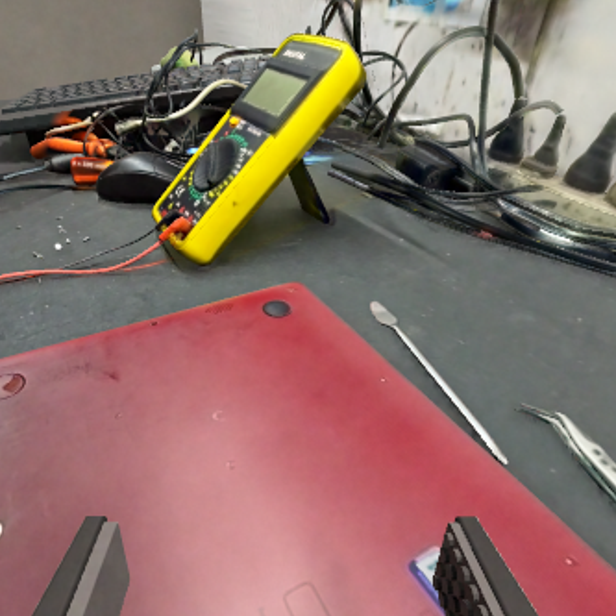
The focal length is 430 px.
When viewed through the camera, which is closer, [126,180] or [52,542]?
[52,542]

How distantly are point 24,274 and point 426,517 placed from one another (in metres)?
0.327

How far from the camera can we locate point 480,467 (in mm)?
197

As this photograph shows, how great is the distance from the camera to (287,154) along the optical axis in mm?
343

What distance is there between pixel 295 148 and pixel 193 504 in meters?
0.269

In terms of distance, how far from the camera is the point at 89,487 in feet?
0.550

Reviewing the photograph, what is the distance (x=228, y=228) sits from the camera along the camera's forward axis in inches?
13.59

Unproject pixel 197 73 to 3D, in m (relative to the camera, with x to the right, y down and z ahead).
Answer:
(-0.149, -0.305, 0.586)

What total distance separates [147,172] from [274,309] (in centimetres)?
25.0

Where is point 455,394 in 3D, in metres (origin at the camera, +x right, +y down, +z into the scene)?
(0.081, 0.050, 0.248)

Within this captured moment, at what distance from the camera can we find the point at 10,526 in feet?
0.495

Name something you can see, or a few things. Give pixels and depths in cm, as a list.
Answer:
- yellow multimeter (306, 76): 34.0 cm
- black keyboard (115, 91): 55.6 cm

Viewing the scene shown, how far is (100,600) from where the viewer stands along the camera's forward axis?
0.255 feet

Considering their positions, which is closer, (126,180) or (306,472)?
(306,472)

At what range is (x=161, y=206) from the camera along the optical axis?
385 mm

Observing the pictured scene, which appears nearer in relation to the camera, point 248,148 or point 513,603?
point 513,603

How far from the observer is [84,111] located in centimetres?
52.5
